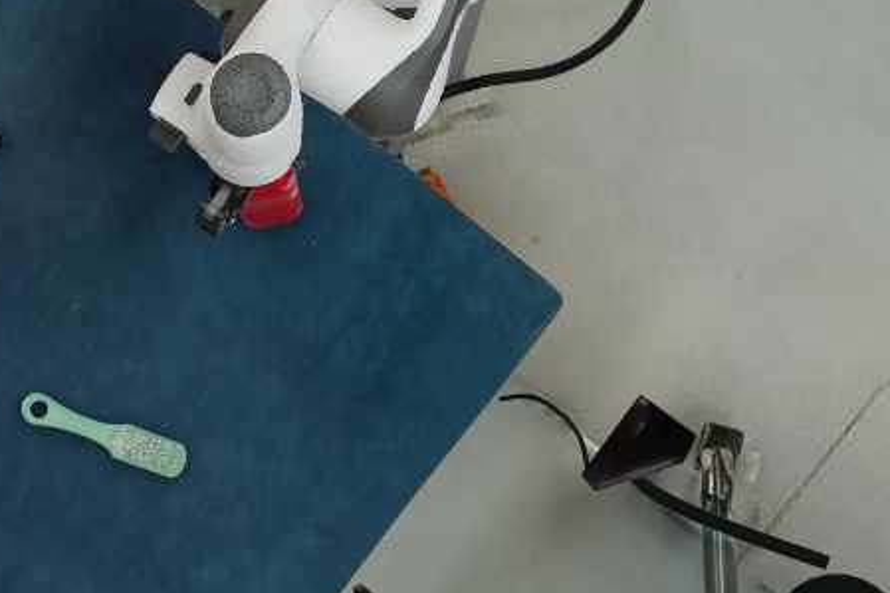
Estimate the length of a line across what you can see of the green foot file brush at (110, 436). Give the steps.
Real size ≈ 16.8 cm
Edges: (22, 403), (184, 464)
Size in the image = √((184 − 22)² + (464 − 403)²) = 173 px
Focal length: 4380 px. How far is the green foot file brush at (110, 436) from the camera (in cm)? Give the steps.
Depth = focal length × real size ÷ size in the image = 4380 × 16.8 ÷ 173 = 425.3 cm
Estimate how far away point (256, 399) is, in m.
4.259
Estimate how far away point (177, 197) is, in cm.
429.1
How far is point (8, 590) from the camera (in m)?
4.234
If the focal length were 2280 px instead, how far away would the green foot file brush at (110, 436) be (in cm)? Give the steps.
Depth = focal length × real size ÷ size in the image = 2280 × 16.8 ÷ 173 = 221.4 cm
